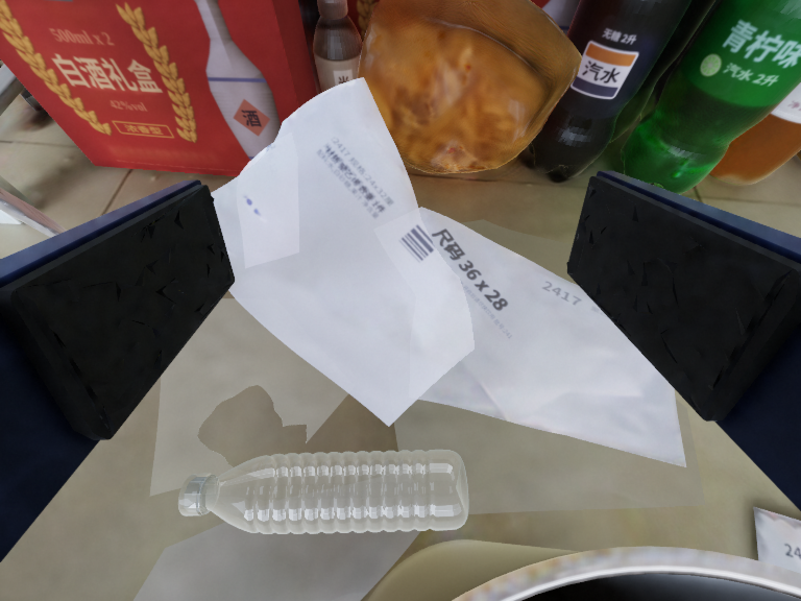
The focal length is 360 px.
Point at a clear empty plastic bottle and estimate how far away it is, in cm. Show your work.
Position in the image: (348, 483)
Edges: (200, 495), (468, 489)
Apparent size = sqrt((468 - 200)^2 + (495 - 489)^2) = 268 px
True size ≈ 20.9 cm
Distance = focal length * true size / apparent size = 360 * 20.9 / 268 = 28.1 cm
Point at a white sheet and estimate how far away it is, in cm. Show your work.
Position in the image: (315, 257)
Edges: (275, 140), (404, 410)
Apparent size = sqrt((404 - 275)^2 + (410 - 140)^2) = 299 px
True size ≈ 30.2 cm
Distance = focal length * true size / apparent size = 360 * 30.2 / 299 = 36.4 cm
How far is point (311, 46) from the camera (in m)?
0.442
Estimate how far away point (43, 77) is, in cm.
39.5
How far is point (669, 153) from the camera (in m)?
0.440
